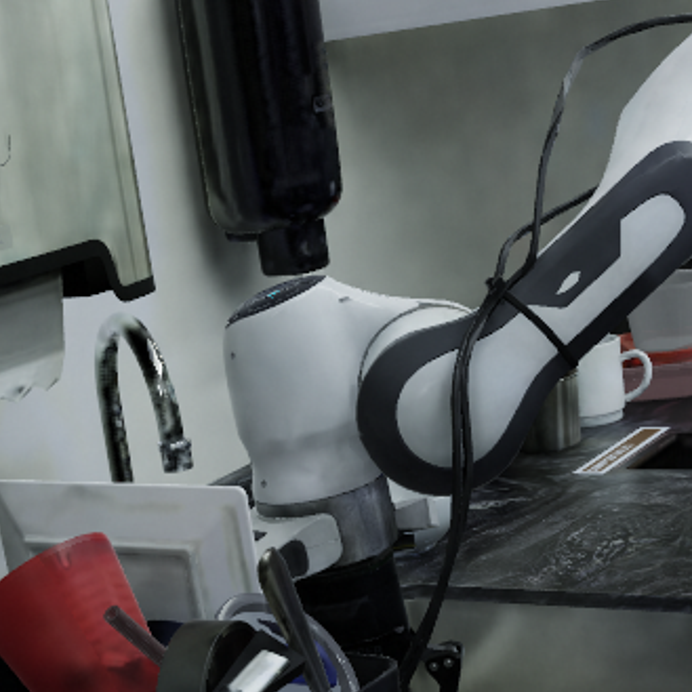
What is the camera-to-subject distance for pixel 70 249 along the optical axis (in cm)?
115.0

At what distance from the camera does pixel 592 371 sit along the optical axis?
205.4cm

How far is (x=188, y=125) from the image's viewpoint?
1.61 m

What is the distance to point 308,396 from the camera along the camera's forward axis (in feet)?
3.83

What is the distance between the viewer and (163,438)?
1261 millimetres

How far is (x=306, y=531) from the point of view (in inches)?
46.18

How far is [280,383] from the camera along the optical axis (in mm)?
1165

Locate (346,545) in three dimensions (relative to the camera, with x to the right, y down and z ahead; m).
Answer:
(0.000, 0.127, 1.185)

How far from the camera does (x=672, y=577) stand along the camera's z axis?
151.9 cm

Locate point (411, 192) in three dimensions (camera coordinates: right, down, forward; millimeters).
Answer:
(66, -156, 1930)

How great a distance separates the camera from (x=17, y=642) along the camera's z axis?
87.1cm
